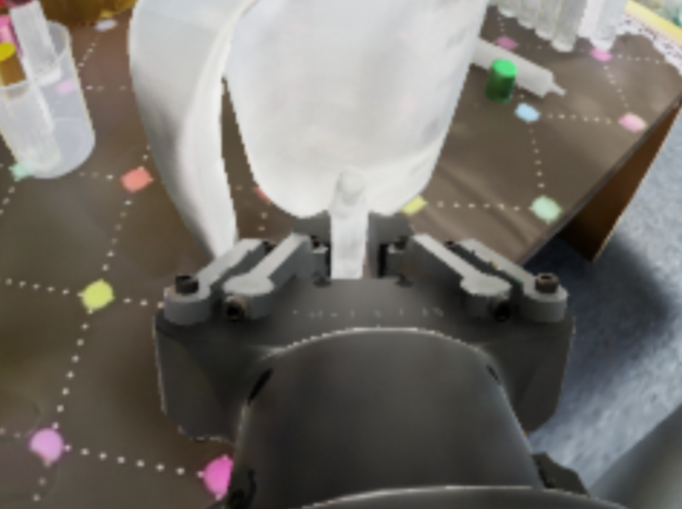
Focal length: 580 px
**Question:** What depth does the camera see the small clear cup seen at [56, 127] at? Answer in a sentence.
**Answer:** From where the picture was taken, the small clear cup seen at [56, 127] is about 25.8 cm away.

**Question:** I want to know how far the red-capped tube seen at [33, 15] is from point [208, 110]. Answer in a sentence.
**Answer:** As the crow flies, the red-capped tube seen at [33, 15] to point [208, 110] is 14.9 cm.

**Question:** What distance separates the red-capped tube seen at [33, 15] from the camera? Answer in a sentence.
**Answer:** Relative to the camera, the red-capped tube seen at [33, 15] sits at a depth of 23.3 cm.

